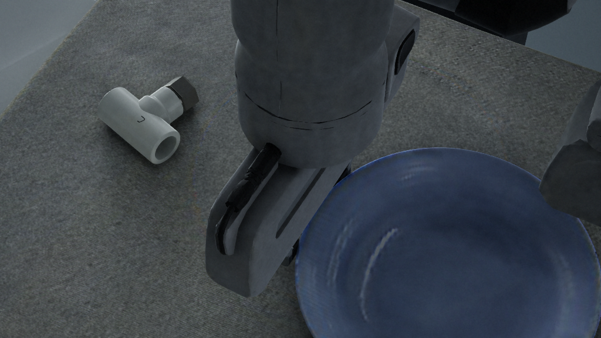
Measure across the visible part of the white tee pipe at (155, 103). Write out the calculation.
Real span ≈ 6.5 cm
Endpoints: (125, 140), (179, 76)
Span in the image = √((179 - 125)² + (140 - 76)²) = 84 px
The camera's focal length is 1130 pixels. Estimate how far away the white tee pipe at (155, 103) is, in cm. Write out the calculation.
Distance = focal length · real span / span in the image = 1130 · 6.5 / 84 = 87.4 cm
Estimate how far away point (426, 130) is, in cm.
84.5
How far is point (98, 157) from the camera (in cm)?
83.2
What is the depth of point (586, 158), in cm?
52.6
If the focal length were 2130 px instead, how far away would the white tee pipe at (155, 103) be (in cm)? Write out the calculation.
Distance = focal length · real span / span in the image = 2130 · 6.5 / 84 = 164.8 cm
